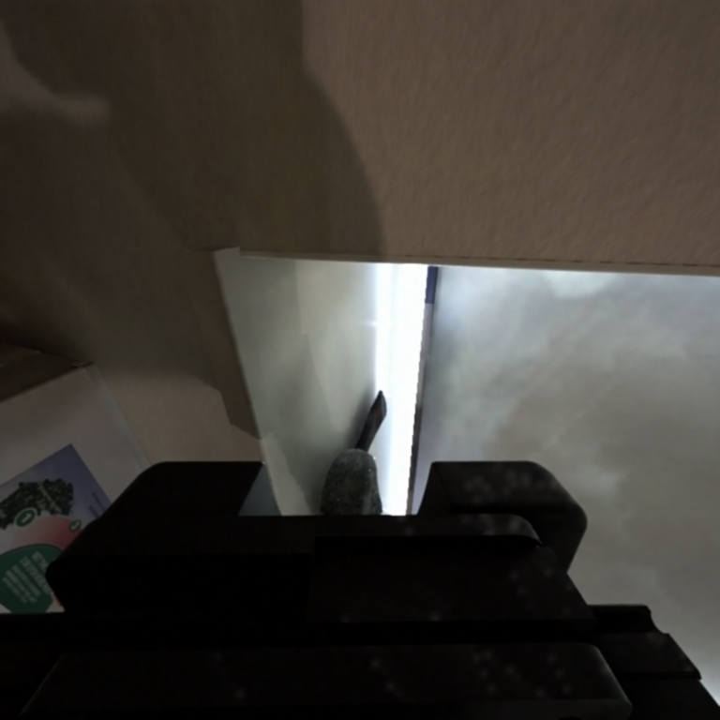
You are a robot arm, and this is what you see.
How far is the point at (416, 458) from me, looking through this camera (inches)? Roughly is fine.
=> That's 26 inches.
Estimate the distance from the camera to the point at (151, 253). In inches, please. Roughly is fine.
=> It's about 6 inches away.
Measure the point at (244, 0) to the point at (23, 345), straight line. In inches, please. Roughly is fine.
=> 13 inches
delta depth the point at (462, 292) vs the point at (472, 23) (inches)? Roughly is fine.
=> Estimated 15 inches.
Does the point at (698, 28) fall at a range of less than 1.9 inches from the camera? Answer yes or no.
=> no
is the point at (23, 345) closer than 30 inches to the camera
Answer yes or no.
=> yes
